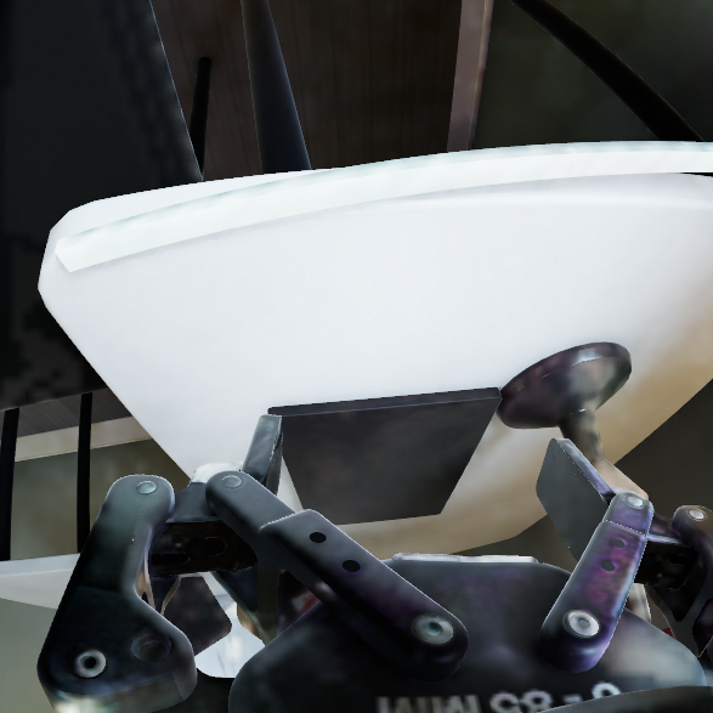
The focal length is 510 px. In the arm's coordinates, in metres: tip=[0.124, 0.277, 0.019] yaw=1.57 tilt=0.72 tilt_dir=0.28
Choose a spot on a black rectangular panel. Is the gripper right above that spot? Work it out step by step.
Black rectangular panel: pixel (403, 456)
Where the gripper would land: (379, 307)
Error right in the picture ≈ 0.038 m
Error up in the picture ≈ -0.154 m
Picture right, in the arm's axes = (cos(yaw), sin(yaw)) = (cos(1.57), sin(1.57)) = (0.001, 1.000)
Picture up, in the arm's axes = (-sin(yaw), cos(yaw)) = (-1.000, 0.001)
Move = error right × picture right + error up × picture up = 0.038 × (0.001, 1.000) + (-0.154) × (-1.000, 0.001) = (0.154, 0.038) m
Target = tip + move = (0.124, 0.277) + (0.154, 0.038) = (0.278, 0.315) m
Length of the move = √(0.154² + 0.038²) = 0.159 m
Lined up (within 0.02 m)? 0.159 ≥ 0.02, so no
